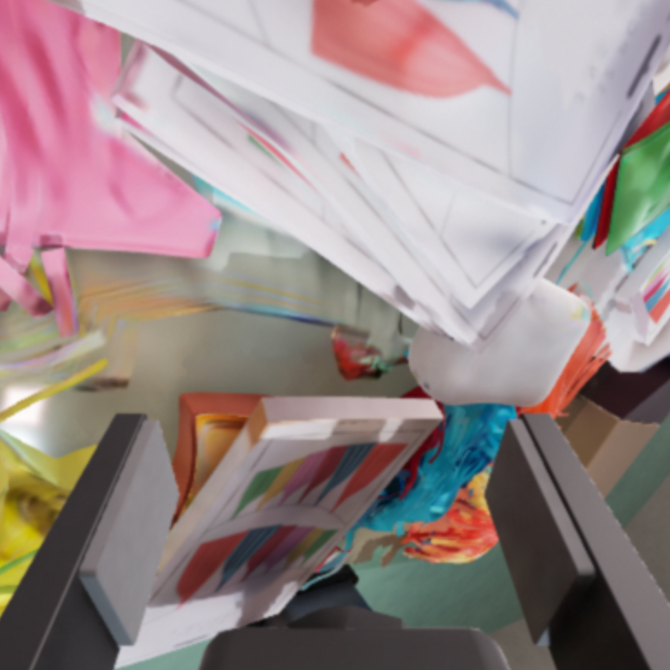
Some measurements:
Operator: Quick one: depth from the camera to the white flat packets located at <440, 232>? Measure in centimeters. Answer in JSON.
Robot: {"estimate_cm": 23.2}
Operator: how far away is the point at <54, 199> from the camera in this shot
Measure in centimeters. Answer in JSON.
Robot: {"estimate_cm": 20.8}
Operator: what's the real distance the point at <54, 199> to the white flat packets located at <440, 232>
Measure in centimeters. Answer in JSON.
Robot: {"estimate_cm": 17.5}
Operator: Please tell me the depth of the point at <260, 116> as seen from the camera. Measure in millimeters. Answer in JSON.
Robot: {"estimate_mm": 178}
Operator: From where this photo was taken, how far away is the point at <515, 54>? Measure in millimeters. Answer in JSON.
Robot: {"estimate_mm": 187}
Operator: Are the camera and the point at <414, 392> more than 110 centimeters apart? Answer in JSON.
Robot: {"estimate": false}
